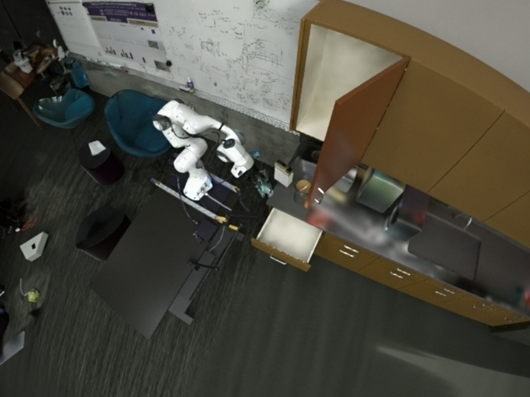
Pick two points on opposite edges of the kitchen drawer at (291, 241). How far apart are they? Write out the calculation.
Physical span ≈ 42.2 cm
Edges: (262, 228), (313, 252)
Span in the image = sqrt((313 - 262)^2 + (252 - 228)^2) = 56 px
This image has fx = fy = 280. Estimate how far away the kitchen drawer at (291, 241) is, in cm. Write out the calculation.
Depth = focal length * physical span / span in the image = 280 * 42.2 / 56 = 211.0 cm
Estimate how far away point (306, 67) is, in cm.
128.0
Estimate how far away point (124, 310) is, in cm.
150.9
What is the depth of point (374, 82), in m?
0.85
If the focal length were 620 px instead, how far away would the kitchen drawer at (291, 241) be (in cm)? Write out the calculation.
Depth = focal length * physical span / span in the image = 620 * 42.2 / 56 = 467.2 cm
